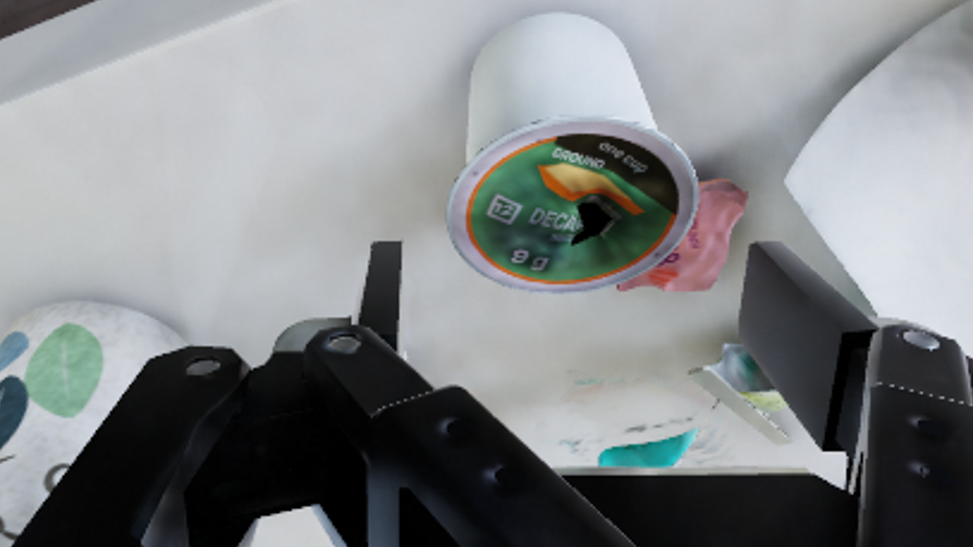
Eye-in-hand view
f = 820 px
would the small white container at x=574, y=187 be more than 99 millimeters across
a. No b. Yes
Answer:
a
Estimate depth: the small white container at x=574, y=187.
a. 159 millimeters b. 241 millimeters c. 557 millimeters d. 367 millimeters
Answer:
a
